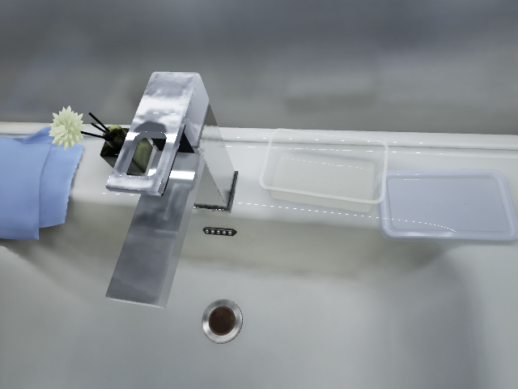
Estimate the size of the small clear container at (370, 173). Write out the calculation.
Physical size ≈ 13.2 cm
Edges: (263, 162), (385, 177)
Size in pixels = √((385 - 263)² + (177 - 162)²) = 123 px
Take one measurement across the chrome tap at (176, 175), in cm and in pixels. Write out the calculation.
Physical size ≈ 18.2 cm
Edges: (125, 302), (208, 100)
Size in pixels = √((208 - 125)² + (302 - 100)²) = 218 px
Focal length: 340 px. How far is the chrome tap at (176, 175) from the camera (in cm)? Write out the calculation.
Distance = focal length · physical size / size in pixels = 340 · 18.2 / 218 = 28.4 cm
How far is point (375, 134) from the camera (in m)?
0.418
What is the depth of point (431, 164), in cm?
40.2
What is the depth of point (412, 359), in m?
0.381
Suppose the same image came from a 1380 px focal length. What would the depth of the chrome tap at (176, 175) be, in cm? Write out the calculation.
Distance = focal length · physical size / size in pixels = 1380 · 18.2 / 218 = 115.2 cm
